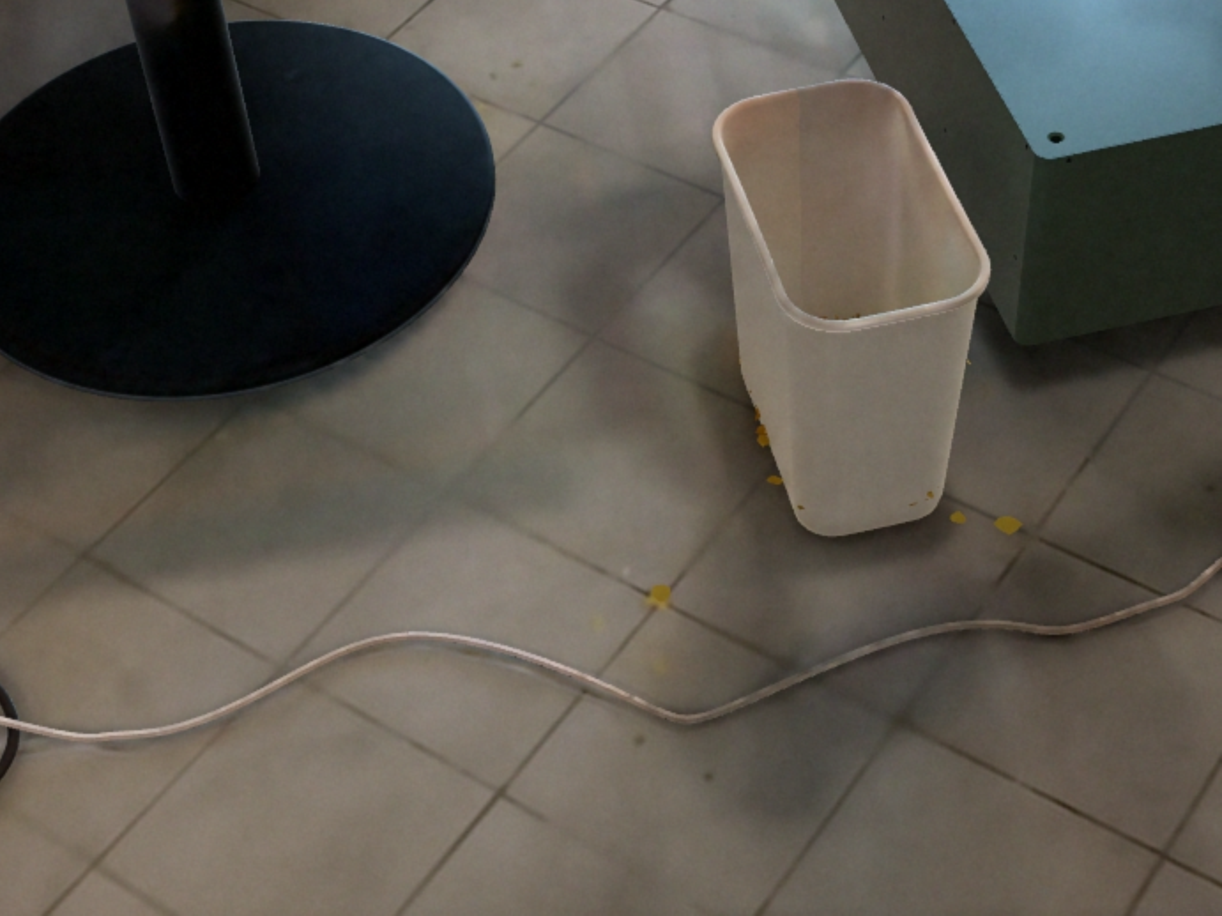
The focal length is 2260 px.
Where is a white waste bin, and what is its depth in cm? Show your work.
Location: (893, 374)
Opposite edges: (835, 81), (892, 524)
Apparent size = sqrt((892 - 835)^2 + (524 - 81)^2) = 447 px
Actual size: about 33.1 cm
Distance = focal length * actual size / apparent size = 2260 * 33.1 / 447 = 167.4 cm
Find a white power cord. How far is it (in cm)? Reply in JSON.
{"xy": [328, 656], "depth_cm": 164.5}
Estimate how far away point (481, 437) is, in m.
1.792
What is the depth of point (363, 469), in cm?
177.8
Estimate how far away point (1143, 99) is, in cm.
164.2
